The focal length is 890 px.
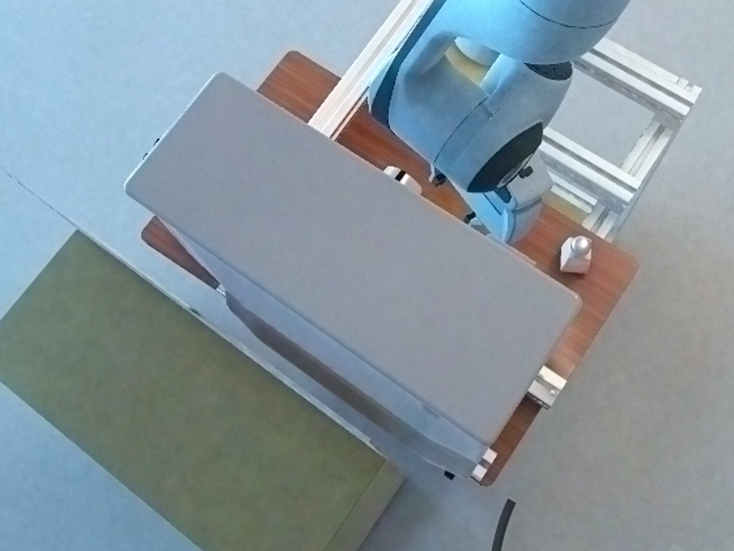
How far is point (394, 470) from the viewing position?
1.548 metres

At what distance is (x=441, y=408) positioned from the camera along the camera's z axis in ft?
2.304

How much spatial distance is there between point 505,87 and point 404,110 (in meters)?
0.106

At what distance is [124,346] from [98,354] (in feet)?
0.139

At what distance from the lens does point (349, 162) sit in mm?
762

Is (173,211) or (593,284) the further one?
(593,284)

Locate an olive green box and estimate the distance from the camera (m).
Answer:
(268, 511), 1.319 m

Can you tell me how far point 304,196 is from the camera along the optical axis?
758mm

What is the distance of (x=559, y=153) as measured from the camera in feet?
4.007

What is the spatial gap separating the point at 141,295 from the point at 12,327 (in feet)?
0.696

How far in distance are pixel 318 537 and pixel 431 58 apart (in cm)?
75.0

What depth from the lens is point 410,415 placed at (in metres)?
0.874

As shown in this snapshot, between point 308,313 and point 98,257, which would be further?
point 98,257

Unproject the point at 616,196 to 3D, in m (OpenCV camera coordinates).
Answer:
(0.340, -0.107, 1.201)

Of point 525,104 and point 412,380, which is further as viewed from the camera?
point 525,104

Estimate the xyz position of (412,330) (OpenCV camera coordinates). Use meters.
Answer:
(0.037, 0.044, 0.720)

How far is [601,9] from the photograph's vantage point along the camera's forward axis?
66.3cm

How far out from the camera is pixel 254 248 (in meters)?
0.750
